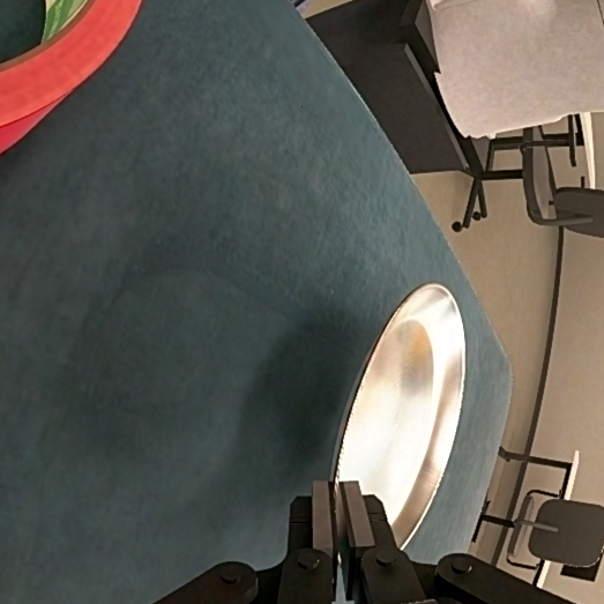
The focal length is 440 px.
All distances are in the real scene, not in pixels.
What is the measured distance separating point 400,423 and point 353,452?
1.75 inches

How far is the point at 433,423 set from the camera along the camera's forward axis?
0.240 meters

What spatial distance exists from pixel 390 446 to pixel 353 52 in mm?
302

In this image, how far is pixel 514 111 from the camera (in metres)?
0.308

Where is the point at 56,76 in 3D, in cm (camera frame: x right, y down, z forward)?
(-5.2, -4.7, 7.4)

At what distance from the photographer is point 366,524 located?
0.111 metres

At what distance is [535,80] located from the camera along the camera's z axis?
0.896 ft

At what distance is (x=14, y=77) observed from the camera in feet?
0.221

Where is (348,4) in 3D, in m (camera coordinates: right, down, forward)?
(0.048, -0.312, 0.386)

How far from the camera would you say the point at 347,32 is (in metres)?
0.349

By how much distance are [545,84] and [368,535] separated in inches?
12.92

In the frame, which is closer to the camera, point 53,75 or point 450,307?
point 53,75

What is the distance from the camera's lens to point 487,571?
0.086m

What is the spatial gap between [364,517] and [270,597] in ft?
0.123

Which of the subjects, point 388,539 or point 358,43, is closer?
point 388,539

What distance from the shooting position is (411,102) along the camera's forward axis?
33.1cm

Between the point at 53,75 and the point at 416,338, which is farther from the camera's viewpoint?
the point at 416,338
